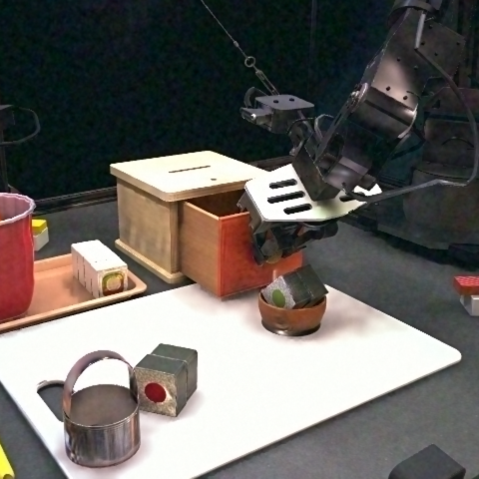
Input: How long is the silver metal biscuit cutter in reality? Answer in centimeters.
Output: 8.1 cm
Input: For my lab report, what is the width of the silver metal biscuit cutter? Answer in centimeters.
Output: 5.5 cm
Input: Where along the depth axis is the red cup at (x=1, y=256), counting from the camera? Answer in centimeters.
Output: 65.8 cm
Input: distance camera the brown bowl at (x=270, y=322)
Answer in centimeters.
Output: 66.6 cm
